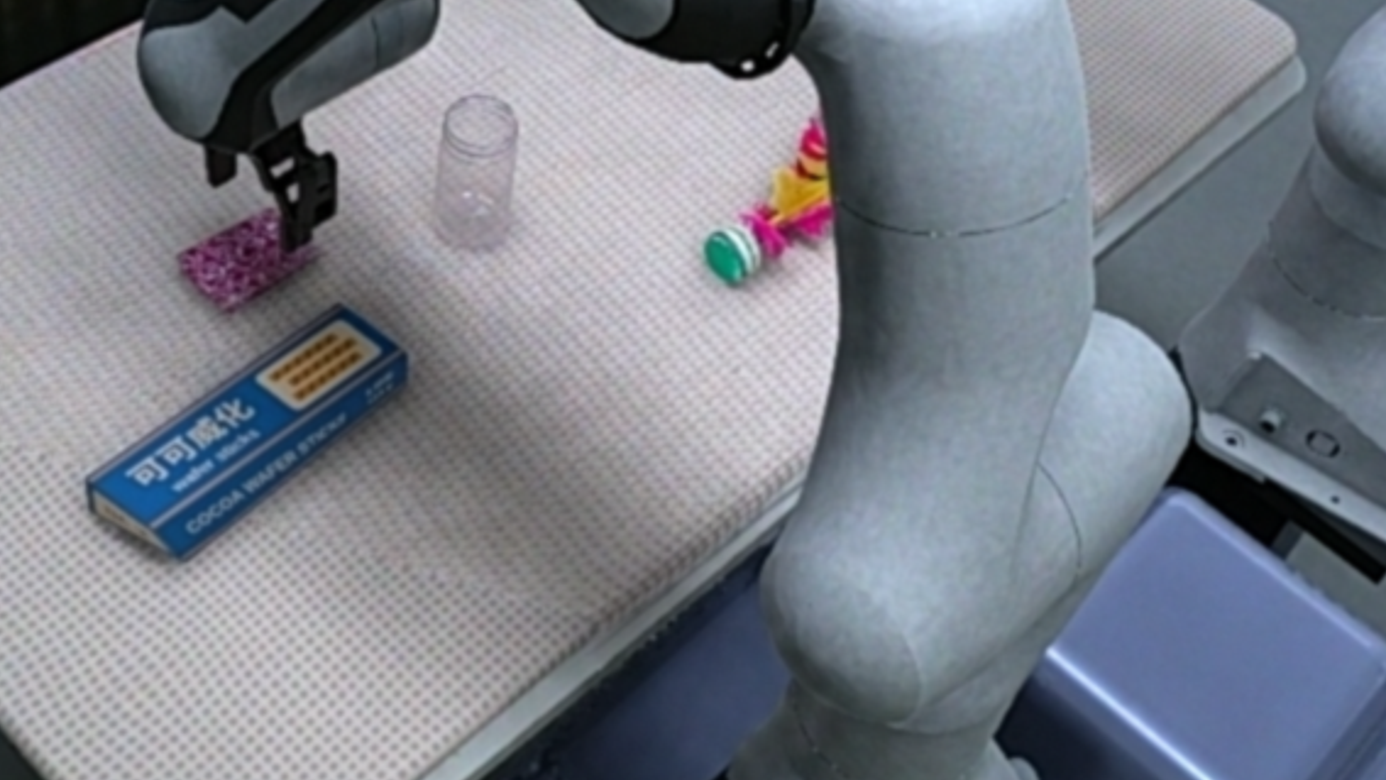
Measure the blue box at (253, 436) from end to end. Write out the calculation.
True span ~ 21.8 cm
Edge pixels: (122, 529), (390, 341)
Apparent span = sqrt((390 - 122)**2 + (529 - 341)**2) = 327 px
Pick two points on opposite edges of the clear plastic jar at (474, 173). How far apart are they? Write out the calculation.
True span ~ 11.4 cm
Edge pixels: (465, 246), (484, 95)
Apparent span = sqrt((484 - 465)**2 + (246 - 95)**2) = 152 px
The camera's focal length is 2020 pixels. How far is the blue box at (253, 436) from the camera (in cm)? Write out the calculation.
Distance = focal length * true span / apparent span = 2020 * 21.8 / 327 = 134.7 cm
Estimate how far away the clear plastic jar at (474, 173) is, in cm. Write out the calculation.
Distance = focal length * true span / apparent span = 2020 * 11.4 / 152 = 151.5 cm
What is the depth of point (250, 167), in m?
1.520
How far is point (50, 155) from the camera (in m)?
1.506
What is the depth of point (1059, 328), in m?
0.852
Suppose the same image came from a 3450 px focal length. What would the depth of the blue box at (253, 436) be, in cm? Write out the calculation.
Distance = focal length * true span / apparent span = 3450 * 21.8 / 327 = 230.0 cm
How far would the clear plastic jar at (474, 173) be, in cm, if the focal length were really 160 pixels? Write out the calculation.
Distance = focal length * true span / apparent span = 160 * 11.4 / 152 = 12.0 cm
